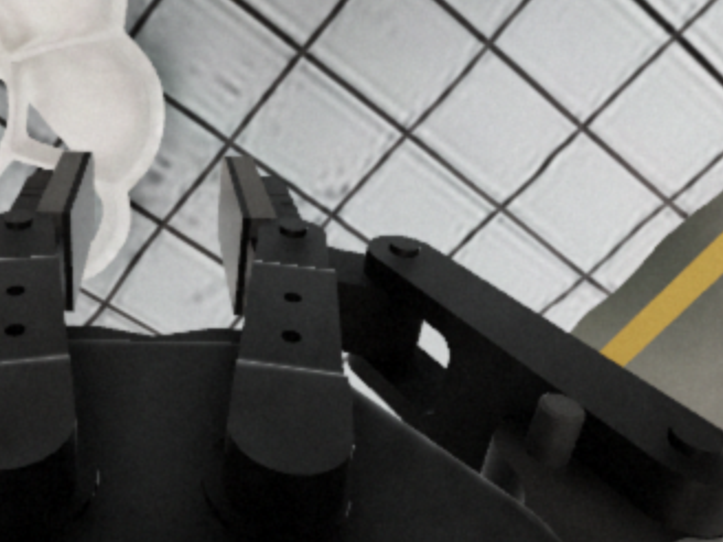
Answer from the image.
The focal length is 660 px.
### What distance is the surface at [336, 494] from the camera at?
The camera sees the surface at [336, 494] at a depth of 6.4 centimetres.

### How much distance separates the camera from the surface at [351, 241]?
In camera coordinates, the surface at [351, 241] has a depth of 25.6 centimetres.

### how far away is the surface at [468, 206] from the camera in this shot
Along the camera's viewing axis, the surface at [468, 206] is 26.1 centimetres out.

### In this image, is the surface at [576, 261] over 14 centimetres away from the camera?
yes

